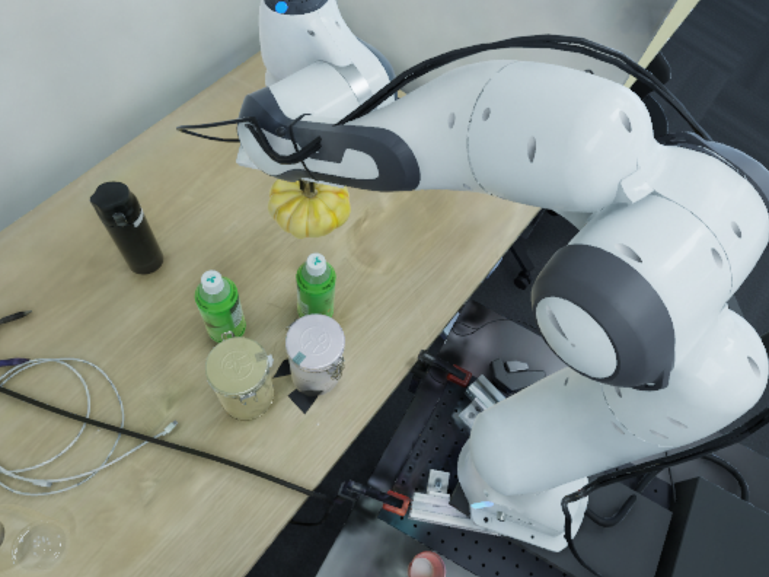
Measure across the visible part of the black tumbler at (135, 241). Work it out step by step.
Real size ~ 6.4 cm
Endpoints: (118, 250), (152, 234)
Size in pixels = sqrt((152 - 118)**2 + (250 - 234)**2) = 38 px
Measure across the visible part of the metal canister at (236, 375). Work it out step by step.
Real size ~ 9.4 cm
Endpoints: (205, 375), (270, 375)
Size in pixels = 270 - 205 = 65 px
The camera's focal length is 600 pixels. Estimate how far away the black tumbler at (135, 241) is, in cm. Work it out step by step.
Depth = focal length * real size / size in pixels = 600 * 6.4 / 38 = 101.1 cm
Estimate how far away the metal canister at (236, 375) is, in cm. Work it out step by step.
Depth = focal length * real size / size in pixels = 600 * 9.4 / 65 = 86.8 cm
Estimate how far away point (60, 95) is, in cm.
114.7
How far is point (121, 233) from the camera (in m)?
0.989
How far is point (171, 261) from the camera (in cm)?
114.7
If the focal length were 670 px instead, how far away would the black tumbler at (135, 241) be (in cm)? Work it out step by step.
Depth = focal length * real size / size in pixels = 670 * 6.4 / 38 = 112.8 cm
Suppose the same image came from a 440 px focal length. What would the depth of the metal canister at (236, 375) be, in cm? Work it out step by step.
Depth = focal length * real size / size in pixels = 440 * 9.4 / 65 = 63.6 cm
